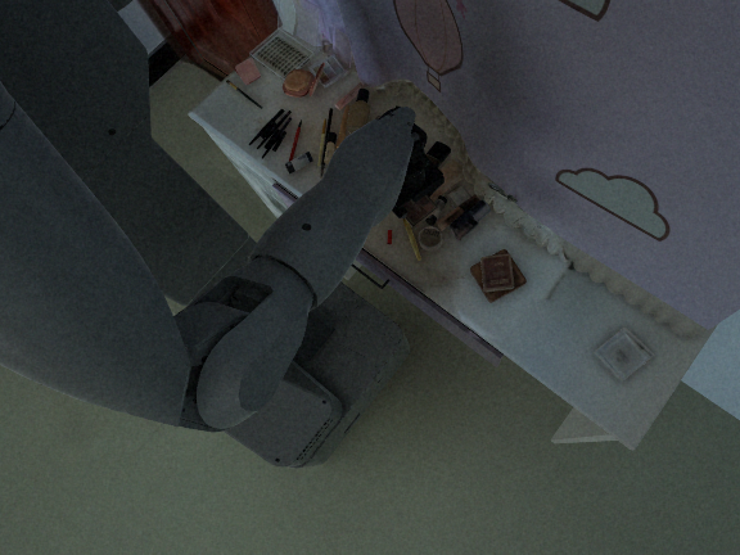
Q1. From this vantage point, how far off is the pink powder compact near 307,89, in inches?
A1. 44.7 inches

Q2. Distance from camera: which is greater, the clear false lash tray near 296,21 or the grey square slab near 619,357?
A2. The clear false lash tray

Q3. From the camera, how far is the eyeshadow palette near 497,271, in inches?
A3. 34.8 inches

